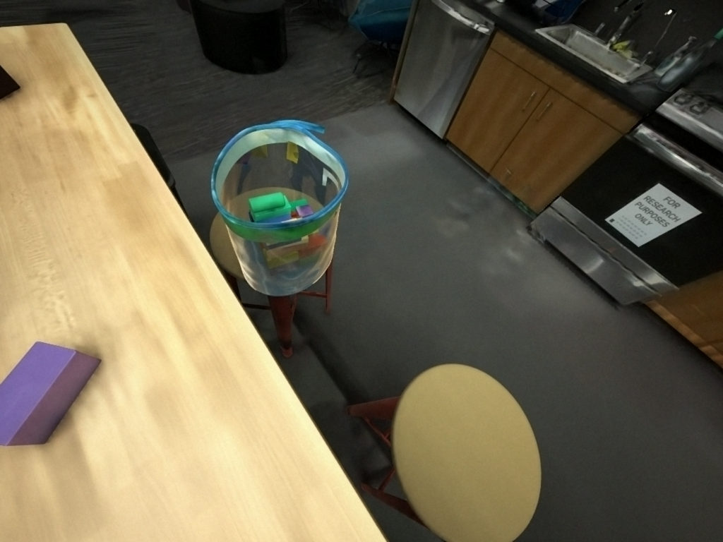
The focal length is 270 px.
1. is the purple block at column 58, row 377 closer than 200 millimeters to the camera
No
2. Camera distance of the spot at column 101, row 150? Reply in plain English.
Estimated at 418 millimeters.
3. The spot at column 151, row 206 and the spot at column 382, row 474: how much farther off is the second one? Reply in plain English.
Approximately 719 millimeters.
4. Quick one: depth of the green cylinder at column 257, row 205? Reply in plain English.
The green cylinder at column 257, row 205 sits about 582 millimeters away.
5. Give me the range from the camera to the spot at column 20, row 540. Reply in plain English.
Estimated at 215 millimeters.
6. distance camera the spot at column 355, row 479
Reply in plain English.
That's 1080 millimeters.
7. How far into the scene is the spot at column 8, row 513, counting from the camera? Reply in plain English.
Close to 221 millimeters.
